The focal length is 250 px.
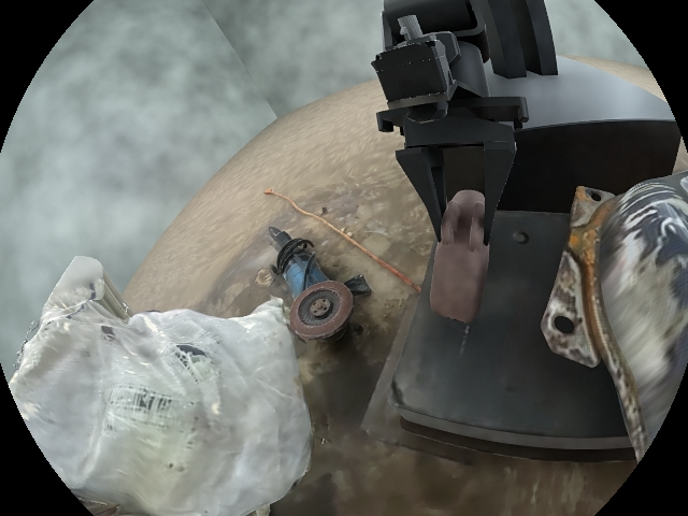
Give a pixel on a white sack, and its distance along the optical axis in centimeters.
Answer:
(206, 430), 16.9 centimeters

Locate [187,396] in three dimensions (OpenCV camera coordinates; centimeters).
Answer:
(-14.5, 12.8, 17.3)

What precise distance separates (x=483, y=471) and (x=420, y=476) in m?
0.086

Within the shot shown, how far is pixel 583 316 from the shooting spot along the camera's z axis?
0.310ft

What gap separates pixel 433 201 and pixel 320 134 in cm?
139.9

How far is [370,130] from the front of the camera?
106.9 cm

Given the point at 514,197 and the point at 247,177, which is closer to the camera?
the point at 514,197

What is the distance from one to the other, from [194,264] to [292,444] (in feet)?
3.195

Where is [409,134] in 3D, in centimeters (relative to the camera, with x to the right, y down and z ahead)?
(4.1, -7.9, 14.1)

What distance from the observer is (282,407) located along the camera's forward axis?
0.254 meters

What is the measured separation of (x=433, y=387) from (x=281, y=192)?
3.216 ft

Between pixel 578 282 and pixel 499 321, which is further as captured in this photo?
pixel 499 321

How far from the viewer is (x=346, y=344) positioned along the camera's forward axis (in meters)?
0.431

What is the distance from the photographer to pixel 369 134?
1.035 meters

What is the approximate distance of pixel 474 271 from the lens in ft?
0.508

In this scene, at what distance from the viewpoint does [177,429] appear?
14.3cm

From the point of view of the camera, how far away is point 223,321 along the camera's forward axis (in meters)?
0.331

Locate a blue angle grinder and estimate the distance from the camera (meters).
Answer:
(330, 300), 0.384 meters

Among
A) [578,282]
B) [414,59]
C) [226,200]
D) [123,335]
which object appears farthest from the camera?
[226,200]
